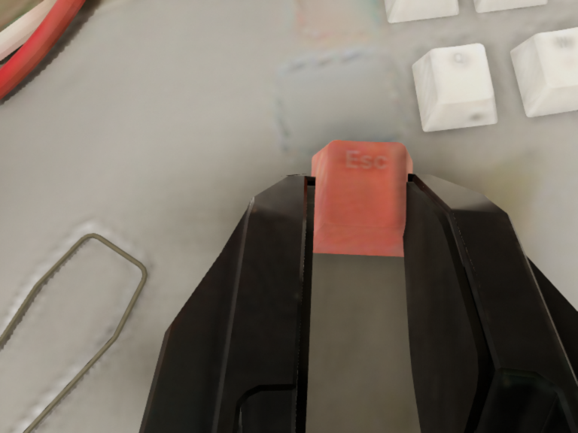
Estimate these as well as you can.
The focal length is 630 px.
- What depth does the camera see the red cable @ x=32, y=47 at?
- ~15.4 centimeters
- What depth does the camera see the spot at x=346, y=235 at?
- ~10.4 centimeters
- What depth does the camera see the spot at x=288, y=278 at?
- ~6.8 centimeters
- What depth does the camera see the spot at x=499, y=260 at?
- ~6.9 centimeters
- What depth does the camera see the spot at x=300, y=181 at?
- ~10.0 centimeters
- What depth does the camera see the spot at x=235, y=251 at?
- ~8.0 centimeters
